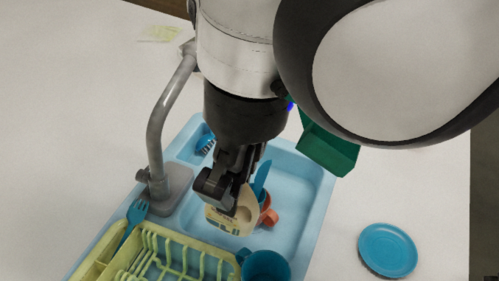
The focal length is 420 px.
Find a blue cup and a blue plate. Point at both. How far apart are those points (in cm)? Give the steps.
Blue cup: pixel (263, 267), depth ~ 51.5 cm
Blue plate: pixel (376, 240), depth ~ 69.4 cm
Offset in the image plane ~ 17.9 cm
Depth offset = 69.4 - 51.5 = 17.9 cm
Distance = sqrt(offset in the image plane**2 + depth offset**2) = sqrt(17.9**2 + 17.9**2) = 25.3 cm
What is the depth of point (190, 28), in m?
1.08
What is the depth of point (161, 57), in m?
0.97
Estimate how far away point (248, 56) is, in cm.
27.2
